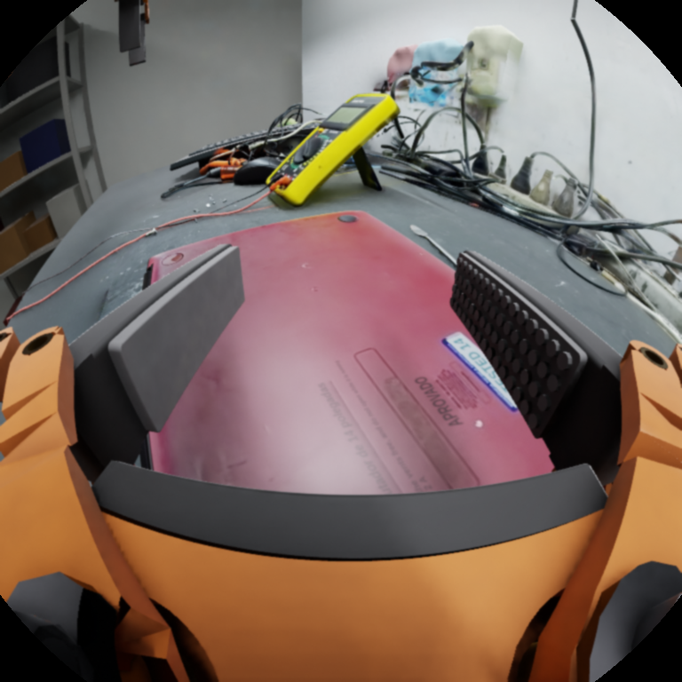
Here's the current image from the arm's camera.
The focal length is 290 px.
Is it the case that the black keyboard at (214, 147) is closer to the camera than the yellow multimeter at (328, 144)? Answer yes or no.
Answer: no
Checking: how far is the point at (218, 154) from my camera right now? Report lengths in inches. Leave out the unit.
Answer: 18.9
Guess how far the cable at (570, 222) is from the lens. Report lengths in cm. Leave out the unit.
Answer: 27.7
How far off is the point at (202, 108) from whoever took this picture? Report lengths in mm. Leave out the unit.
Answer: 1240
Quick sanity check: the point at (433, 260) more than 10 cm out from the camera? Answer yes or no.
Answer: yes
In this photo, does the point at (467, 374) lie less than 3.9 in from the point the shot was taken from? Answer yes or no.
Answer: no
